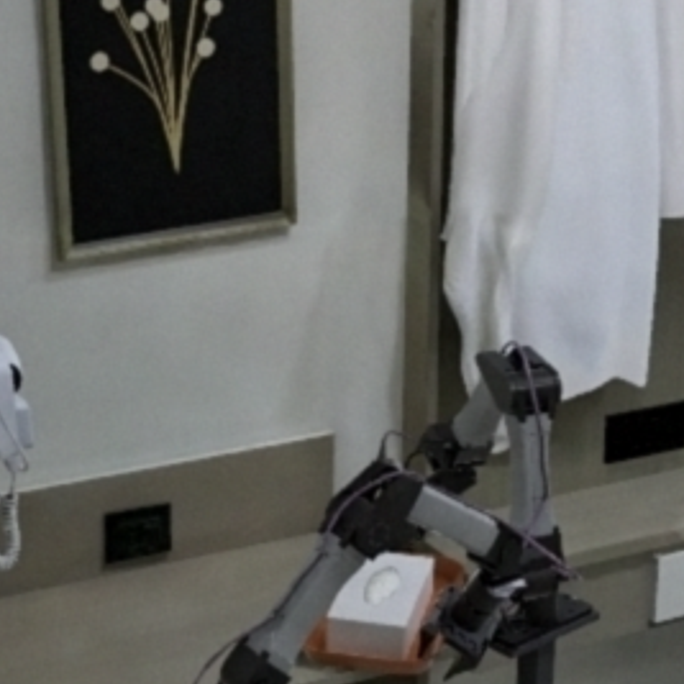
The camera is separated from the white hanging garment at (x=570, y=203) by 3.20 m.
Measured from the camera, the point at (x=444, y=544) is 3.33 m away.
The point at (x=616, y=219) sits 3.26 m from the camera.
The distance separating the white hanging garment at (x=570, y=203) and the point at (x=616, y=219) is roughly 0.11 m.
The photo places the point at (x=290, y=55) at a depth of 2.98 m.
